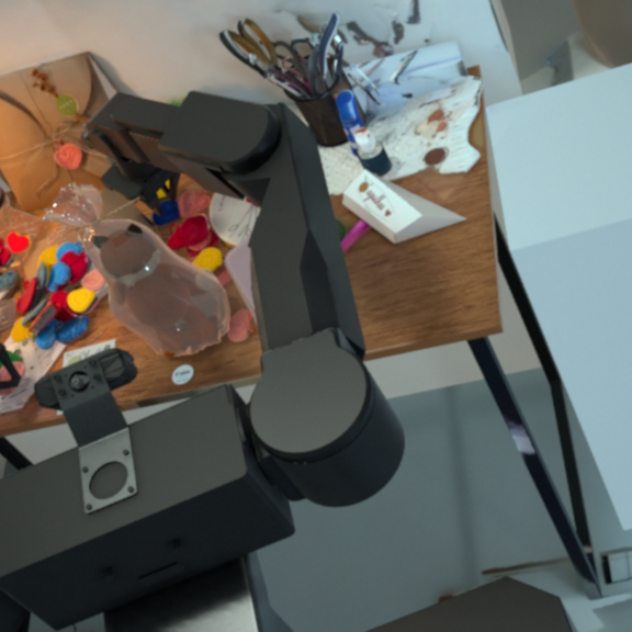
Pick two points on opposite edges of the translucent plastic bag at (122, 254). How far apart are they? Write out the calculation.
Physical size ~ 27.3 cm
Endpoints: (60, 190), (211, 344)
Size in the image = sqrt((211 - 60)**2 + (344 - 190)**2) = 216 px
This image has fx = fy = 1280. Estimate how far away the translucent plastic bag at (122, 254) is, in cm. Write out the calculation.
Distance from the camera = focal length * physical size / size in the image = 1280 * 27.3 / 216 = 161.8 cm
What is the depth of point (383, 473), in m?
1.19
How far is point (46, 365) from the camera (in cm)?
170.1
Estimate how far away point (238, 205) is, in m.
1.75
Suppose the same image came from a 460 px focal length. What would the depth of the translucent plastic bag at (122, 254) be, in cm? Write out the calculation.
Distance from the camera = focal length * physical size / size in the image = 460 * 27.3 / 216 = 58.1 cm
